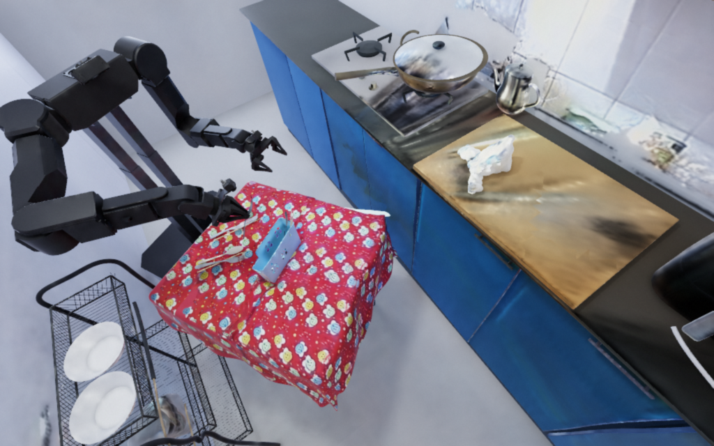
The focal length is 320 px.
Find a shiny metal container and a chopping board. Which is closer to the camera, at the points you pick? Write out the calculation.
Shiny metal container: at (519, 79), depth: about 107.5 cm
Chopping board: at (551, 193), depth: about 94.0 cm
Compare the depths: 94.0 < 107.5
Answer: chopping board
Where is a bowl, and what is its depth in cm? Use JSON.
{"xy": [89, 424], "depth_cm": 80.6}
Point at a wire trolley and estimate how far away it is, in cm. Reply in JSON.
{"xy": [153, 442], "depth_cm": 69.9}
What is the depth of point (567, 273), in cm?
79.7
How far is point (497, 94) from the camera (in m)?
1.183
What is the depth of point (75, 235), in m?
0.790
